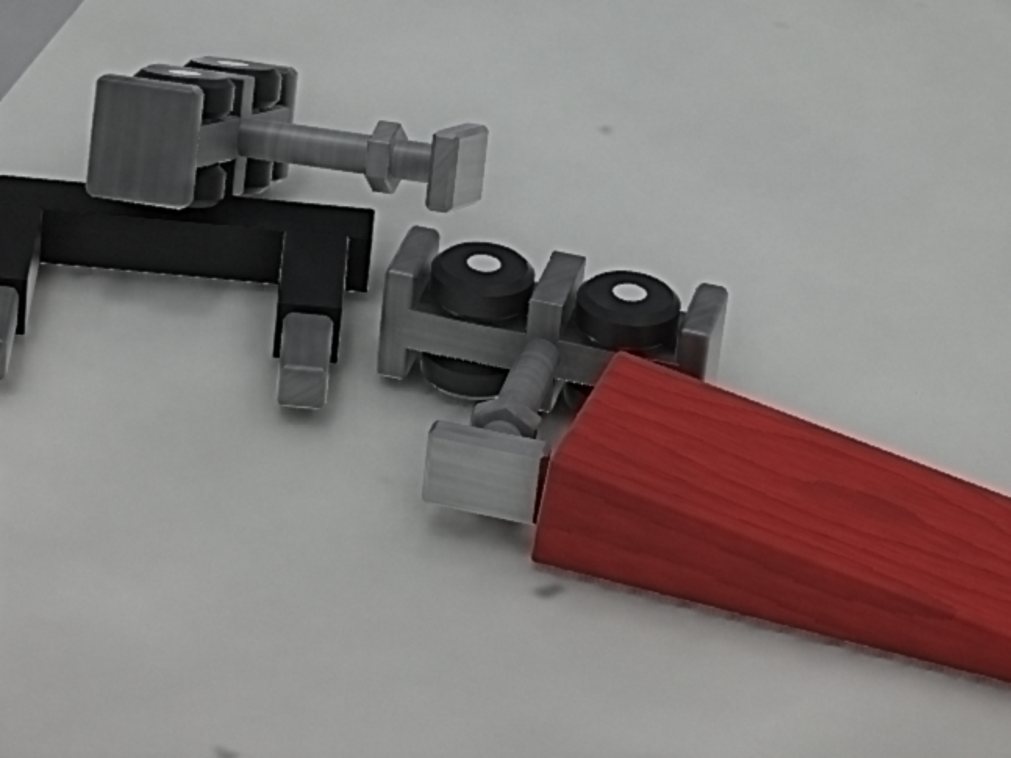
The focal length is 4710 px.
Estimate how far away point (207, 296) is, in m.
0.58
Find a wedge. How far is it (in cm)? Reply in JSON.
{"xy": [899, 552], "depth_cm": 53.2}
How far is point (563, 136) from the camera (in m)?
0.63
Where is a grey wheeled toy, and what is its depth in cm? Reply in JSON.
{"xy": [163, 160], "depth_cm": 57.2}
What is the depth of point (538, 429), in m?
0.55
